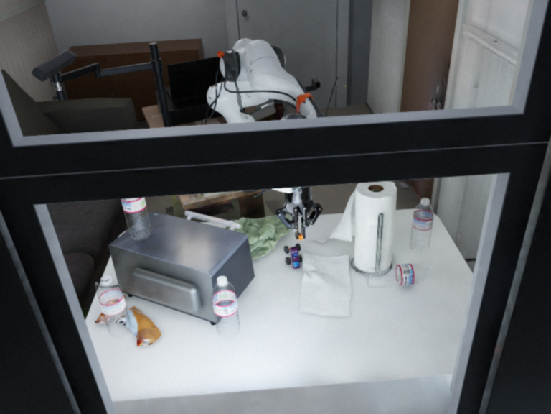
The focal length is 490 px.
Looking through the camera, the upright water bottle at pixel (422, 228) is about 5.3 ft away.
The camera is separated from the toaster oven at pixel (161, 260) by 4.5 ft.
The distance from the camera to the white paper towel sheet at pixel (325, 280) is 5.1 ft.
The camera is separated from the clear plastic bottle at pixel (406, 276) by 4.9 ft.
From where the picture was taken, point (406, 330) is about 4.5 ft away.
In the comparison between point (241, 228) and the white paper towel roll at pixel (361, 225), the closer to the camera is the white paper towel roll at pixel (361, 225).
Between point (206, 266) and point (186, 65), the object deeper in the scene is point (186, 65).
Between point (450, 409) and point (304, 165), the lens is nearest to point (304, 165).
